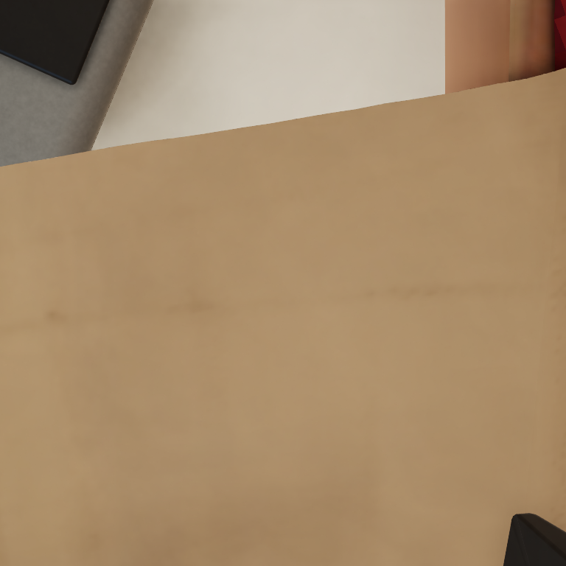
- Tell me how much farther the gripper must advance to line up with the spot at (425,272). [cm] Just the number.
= 2.7
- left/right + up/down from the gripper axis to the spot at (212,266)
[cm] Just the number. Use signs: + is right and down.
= (0.2, -3.4)
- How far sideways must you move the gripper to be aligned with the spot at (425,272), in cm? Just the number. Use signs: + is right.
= 3.5
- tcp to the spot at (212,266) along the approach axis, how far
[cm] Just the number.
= 2.3
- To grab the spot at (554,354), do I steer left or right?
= right
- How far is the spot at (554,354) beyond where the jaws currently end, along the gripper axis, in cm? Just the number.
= 3.0
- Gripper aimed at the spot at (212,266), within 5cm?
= Yes.
